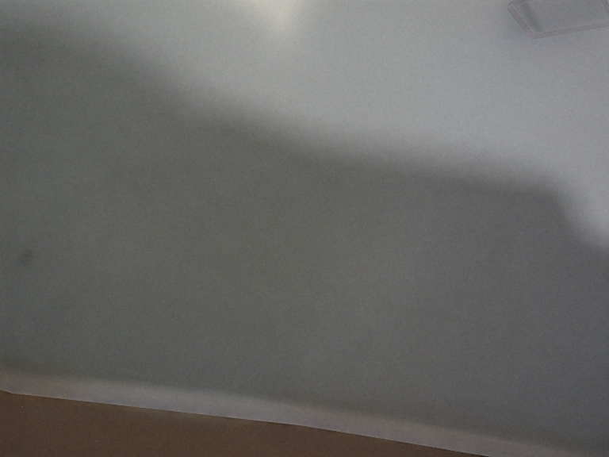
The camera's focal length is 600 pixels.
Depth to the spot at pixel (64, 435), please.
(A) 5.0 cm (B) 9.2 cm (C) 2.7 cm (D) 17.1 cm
B
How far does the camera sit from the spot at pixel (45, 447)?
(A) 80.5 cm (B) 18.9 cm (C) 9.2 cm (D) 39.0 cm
C
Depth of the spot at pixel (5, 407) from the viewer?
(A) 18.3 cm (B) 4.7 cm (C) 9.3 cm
C
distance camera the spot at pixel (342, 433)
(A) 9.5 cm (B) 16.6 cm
A
